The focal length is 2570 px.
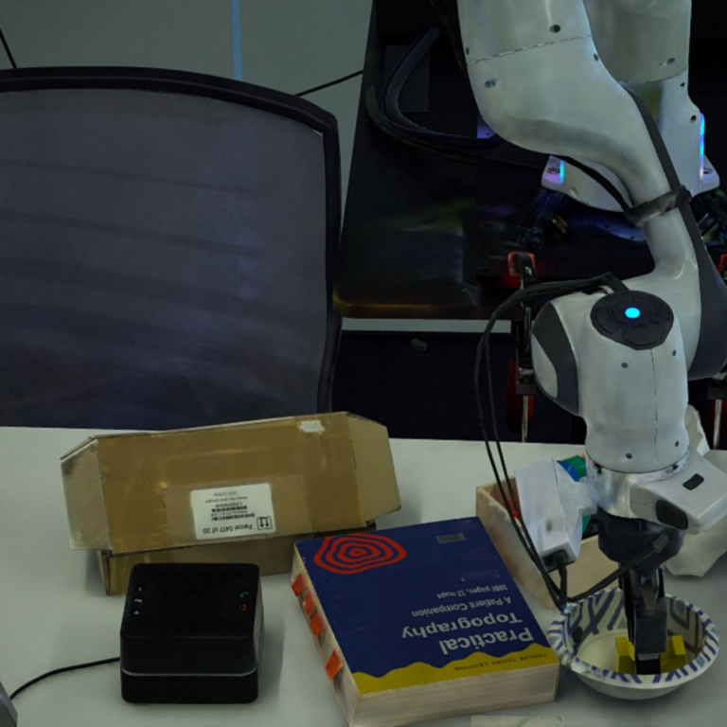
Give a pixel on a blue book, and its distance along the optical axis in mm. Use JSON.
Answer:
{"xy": [462, 607], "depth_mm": 2315}

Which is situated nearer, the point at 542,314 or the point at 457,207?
the point at 542,314

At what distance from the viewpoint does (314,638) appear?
2343 mm

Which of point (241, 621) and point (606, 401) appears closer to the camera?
point (606, 401)

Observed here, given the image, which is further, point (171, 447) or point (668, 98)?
point (668, 98)

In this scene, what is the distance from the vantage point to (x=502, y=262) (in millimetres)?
2646

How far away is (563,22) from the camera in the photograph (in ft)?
7.08

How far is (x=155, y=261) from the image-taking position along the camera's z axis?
285.2cm

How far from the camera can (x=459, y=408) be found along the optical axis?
4.17 metres

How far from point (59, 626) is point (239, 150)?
66.0cm

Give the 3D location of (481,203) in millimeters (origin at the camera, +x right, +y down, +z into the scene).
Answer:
(127, -172, 2763)

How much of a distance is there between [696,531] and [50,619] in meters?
0.63

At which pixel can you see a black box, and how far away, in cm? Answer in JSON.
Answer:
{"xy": [174, 637], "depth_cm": 223.5}

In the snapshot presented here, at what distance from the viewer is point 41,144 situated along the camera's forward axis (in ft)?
9.28

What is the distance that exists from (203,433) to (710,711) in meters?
0.55

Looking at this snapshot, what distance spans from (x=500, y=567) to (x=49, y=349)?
2.377 feet

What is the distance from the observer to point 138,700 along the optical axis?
2264 millimetres

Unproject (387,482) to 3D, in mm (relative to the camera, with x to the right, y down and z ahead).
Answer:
(23, 114, 2456)

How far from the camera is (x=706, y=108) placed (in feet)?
9.75
